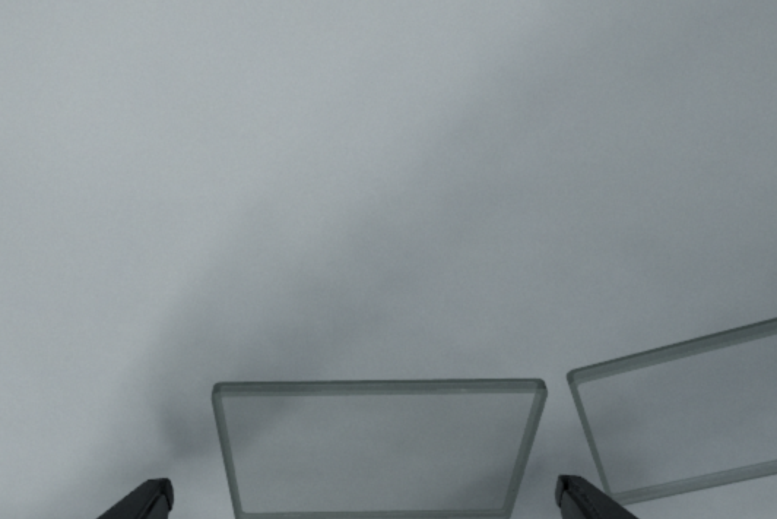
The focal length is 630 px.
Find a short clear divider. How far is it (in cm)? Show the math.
Position in the image: (473, 423)
Opposite edges: (222, 454), (531, 450)
Apparent size = sqrt((531 - 222)^2 + (454 - 450)^2) = 309 px
Real size: about 5.1 cm
Depth = focal length * real size / apparent size = 630 * 5.1 / 309 = 10.4 cm
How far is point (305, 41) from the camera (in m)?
0.06
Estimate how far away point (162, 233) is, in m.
0.08
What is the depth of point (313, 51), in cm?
6.4
